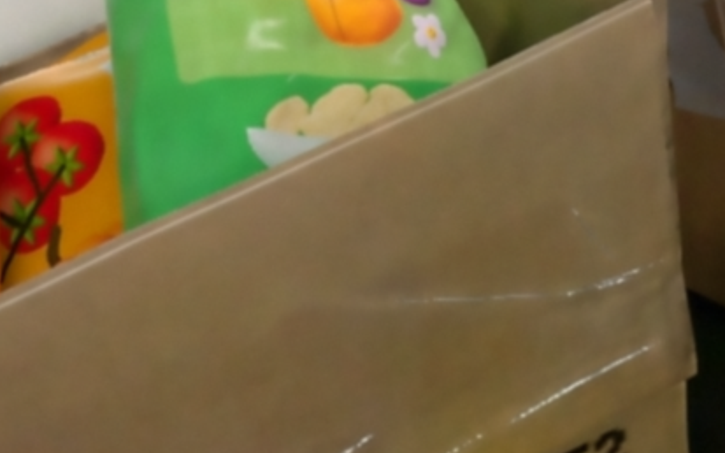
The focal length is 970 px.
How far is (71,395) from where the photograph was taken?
0.619ft

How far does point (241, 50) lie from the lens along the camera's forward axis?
0.24 metres

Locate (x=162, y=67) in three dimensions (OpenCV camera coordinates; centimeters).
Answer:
(-4.9, -3.8, 23.5)

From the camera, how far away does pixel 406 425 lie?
23.0 cm

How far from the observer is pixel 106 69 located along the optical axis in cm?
31.1

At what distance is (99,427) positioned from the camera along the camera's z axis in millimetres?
193

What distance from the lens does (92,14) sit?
0.38m

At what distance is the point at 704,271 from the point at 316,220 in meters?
0.20

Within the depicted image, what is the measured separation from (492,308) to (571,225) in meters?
0.03

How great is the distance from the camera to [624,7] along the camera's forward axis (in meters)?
0.23

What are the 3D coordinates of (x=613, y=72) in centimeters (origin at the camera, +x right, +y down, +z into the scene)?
(5.3, -3.3, 23.0)

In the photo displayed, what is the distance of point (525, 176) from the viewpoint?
0.23 metres

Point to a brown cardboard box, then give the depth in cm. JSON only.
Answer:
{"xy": [518, 248], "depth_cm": 23.2}
